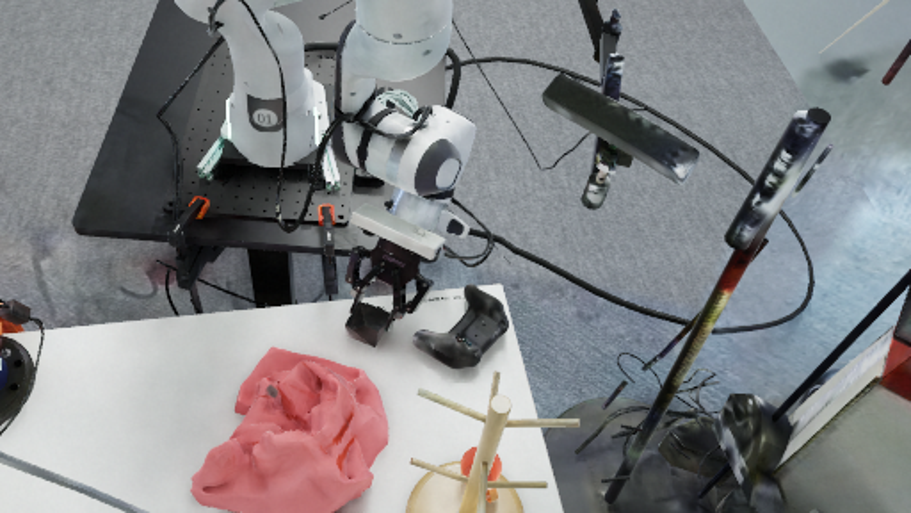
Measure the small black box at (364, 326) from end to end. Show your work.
True size: about 5.9 cm
Edge pixels: (359, 341), (373, 306)
Apparent size = sqrt((373 - 359)^2 + (341 - 306)^2) = 38 px
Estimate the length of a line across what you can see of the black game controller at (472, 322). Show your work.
True size: about 13.8 cm
Edge pixels: (436, 359), (496, 299)
Apparent size = sqrt((496 - 436)^2 + (359 - 299)^2) = 85 px
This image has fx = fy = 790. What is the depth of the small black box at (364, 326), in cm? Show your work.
Depth = focal length * true size / apparent size = 790 * 5.9 / 38 = 122.7 cm
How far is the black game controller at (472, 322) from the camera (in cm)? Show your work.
Depth = focal length * true size / apparent size = 790 * 13.8 / 85 = 128.3 cm
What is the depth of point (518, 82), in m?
2.803
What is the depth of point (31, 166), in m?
2.352
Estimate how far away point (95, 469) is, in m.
1.097
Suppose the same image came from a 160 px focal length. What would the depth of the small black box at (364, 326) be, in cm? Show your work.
Depth = focal length * true size / apparent size = 160 * 5.9 / 38 = 24.8 cm
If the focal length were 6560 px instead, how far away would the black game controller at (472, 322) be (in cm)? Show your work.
Depth = focal length * true size / apparent size = 6560 * 13.8 / 85 = 1065.0 cm
